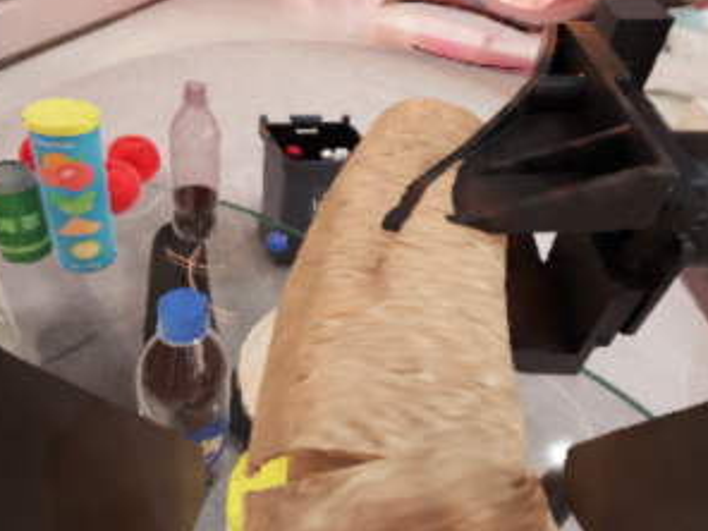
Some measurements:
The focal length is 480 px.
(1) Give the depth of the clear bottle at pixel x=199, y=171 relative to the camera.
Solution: 23.2 inches from the camera.
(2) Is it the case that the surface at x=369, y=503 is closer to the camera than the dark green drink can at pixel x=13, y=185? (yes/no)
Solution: Yes.
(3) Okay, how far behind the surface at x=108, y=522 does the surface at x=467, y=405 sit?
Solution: It's 1.7 inches farther away.
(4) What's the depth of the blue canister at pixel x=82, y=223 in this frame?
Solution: The camera is 21.5 inches from the blue canister at pixel x=82, y=223.
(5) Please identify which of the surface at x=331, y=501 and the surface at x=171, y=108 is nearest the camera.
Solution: The surface at x=331, y=501, it seems.
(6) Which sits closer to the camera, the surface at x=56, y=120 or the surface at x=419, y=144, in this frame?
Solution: the surface at x=419, y=144
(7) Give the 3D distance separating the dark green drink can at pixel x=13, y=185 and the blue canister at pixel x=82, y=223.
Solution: Somewhere around 3.1 inches.
